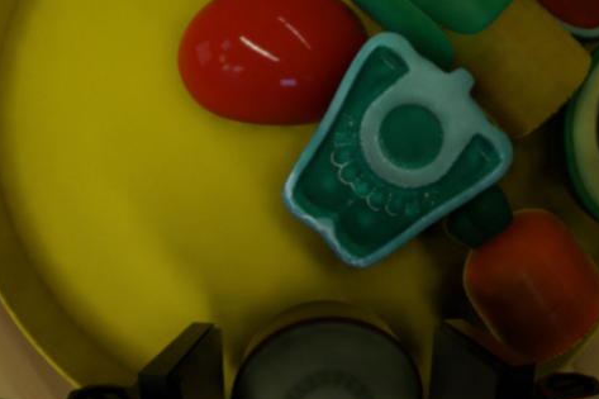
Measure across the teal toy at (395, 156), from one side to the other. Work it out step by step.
True size: about 4.1 cm
Edge pixels: (333, 98), (452, 210)
Apparent size = sqrt((452 - 333)^2 + (210 - 98)^2) = 163 px
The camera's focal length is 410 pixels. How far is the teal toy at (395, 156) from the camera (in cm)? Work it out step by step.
Distance from the camera = focal length * true size / apparent size = 410 * 4.1 / 163 = 10.3 cm
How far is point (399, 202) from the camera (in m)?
0.101
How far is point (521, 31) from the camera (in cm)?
8.3
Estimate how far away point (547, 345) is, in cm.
8.5
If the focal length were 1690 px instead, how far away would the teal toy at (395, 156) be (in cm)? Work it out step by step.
Distance from the camera = focal length * true size / apparent size = 1690 * 4.1 / 163 = 42.5 cm
